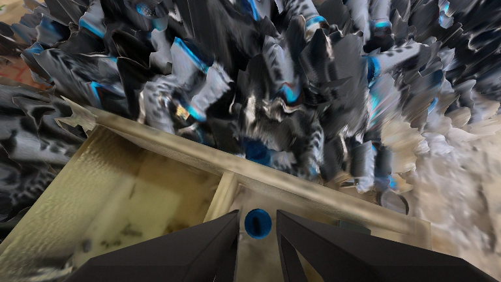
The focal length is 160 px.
Test: the blue cap at (252, 220) width greater than 0.028 m? (Y/N) -> N.
